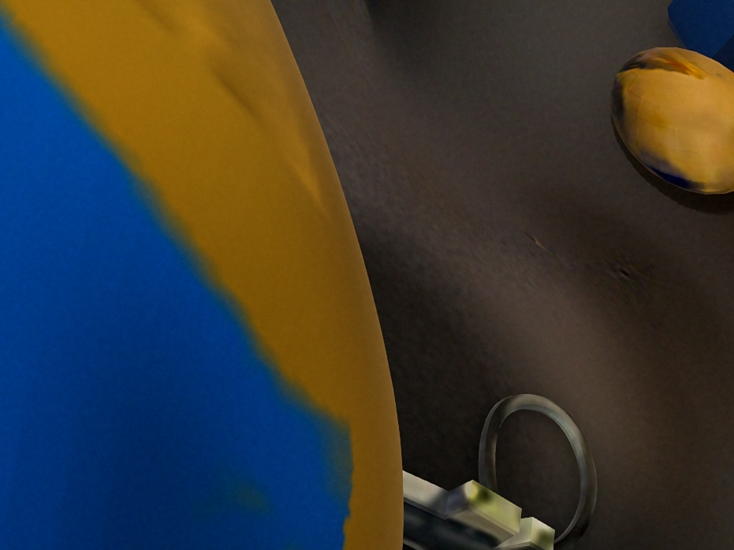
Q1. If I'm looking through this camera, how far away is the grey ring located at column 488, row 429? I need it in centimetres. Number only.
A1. 40.3

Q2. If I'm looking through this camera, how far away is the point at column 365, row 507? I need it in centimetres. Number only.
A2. 8.6

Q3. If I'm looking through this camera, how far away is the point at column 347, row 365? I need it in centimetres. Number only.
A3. 8.5

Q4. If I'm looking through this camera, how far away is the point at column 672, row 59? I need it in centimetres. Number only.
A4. 62.4

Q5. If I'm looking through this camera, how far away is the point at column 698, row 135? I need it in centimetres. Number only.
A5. 57.2

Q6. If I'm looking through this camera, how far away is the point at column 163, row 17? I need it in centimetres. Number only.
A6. 6.8

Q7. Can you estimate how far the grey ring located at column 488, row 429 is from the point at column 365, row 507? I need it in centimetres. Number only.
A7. 32.6

